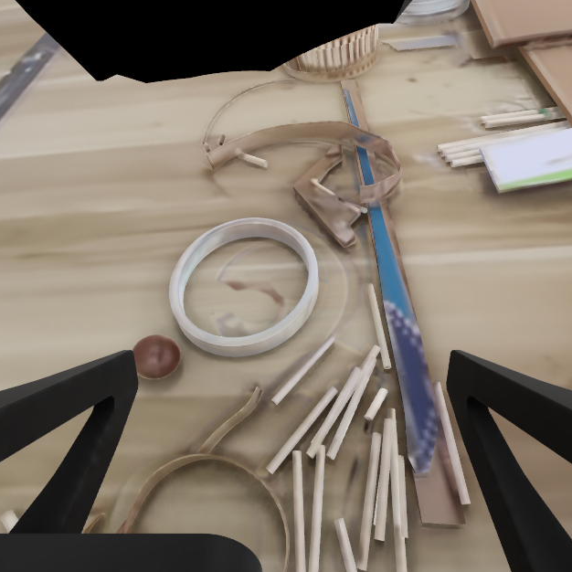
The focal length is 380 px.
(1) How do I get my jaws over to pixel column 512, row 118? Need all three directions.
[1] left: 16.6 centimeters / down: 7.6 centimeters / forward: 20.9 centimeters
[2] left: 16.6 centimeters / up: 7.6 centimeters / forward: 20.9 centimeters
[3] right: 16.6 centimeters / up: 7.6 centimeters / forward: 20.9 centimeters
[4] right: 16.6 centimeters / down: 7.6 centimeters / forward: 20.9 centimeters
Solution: 3
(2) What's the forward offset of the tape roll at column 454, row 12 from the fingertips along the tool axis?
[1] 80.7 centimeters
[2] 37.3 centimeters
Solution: 2
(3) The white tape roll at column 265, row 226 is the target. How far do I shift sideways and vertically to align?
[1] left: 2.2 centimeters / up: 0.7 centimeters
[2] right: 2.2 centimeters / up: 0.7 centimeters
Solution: 1
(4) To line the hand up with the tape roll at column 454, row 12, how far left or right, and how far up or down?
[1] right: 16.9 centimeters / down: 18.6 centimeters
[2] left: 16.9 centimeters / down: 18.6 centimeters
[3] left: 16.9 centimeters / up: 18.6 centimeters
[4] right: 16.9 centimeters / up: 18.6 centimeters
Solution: 4
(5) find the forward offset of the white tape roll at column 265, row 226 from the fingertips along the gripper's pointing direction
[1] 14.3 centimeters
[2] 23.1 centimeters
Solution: 1
